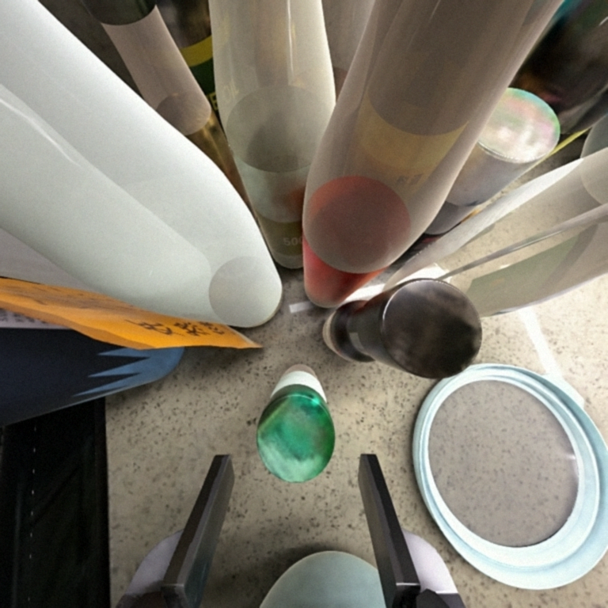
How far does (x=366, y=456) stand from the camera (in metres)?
0.087

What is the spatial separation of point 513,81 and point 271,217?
182mm

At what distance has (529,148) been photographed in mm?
91

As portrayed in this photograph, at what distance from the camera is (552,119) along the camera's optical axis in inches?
3.69

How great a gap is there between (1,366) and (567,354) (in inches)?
18.26

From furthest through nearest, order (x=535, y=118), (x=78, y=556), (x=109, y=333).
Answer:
1. (x=78, y=556)
2. (x=535, y=118)
3. (x=109, y=333)

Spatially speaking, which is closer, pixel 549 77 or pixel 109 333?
pixel 109 333

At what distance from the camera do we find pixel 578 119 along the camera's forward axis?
109 millimetres

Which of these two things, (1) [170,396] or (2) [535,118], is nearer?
(2) [535,118]

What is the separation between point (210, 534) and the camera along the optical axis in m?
0.069

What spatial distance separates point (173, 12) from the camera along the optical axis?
0.098 m

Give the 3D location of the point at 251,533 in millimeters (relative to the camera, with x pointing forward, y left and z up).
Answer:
(176, 52, -228)

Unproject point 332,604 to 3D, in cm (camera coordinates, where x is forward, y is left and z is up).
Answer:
(11.2, -1.8, -19.0)

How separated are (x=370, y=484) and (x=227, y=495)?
2.64 inches

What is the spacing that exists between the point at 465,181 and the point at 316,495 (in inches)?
11.52

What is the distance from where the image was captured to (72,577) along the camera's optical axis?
0.486 feet

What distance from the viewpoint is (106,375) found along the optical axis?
130mm
